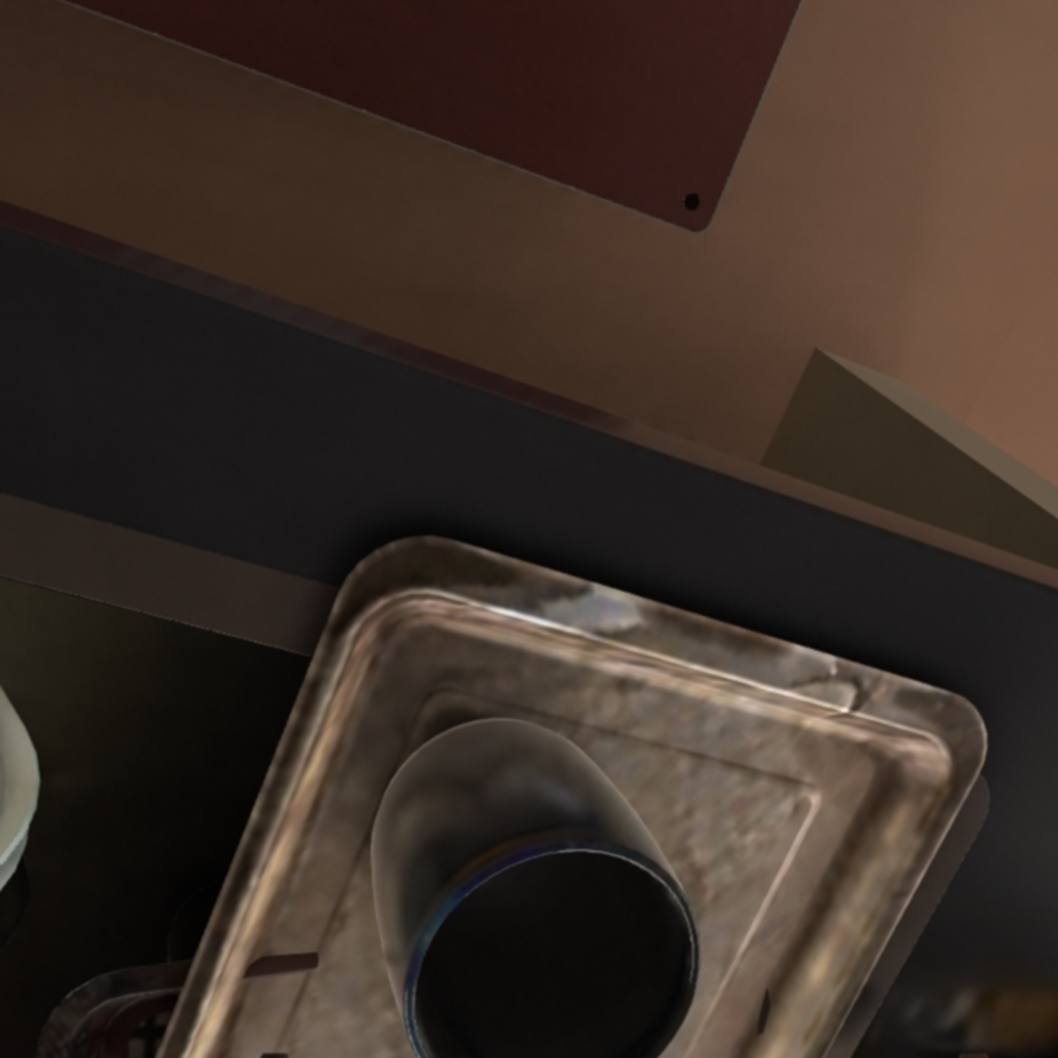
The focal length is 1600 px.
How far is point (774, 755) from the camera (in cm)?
49.1
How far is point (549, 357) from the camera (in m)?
1.494
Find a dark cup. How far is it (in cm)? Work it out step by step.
Position in the image: (491, 832)
Endpoints: (385, 961), (670, 866)
Apparent size = √((670 - 385)² + (961 - 866)²) = 300 px
Physical size ≈ 7.3 cm
Depth = focal length × physical size / apparent size = 1600 × 7.3 / 300 = 38.9 cm
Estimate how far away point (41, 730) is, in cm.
57.2
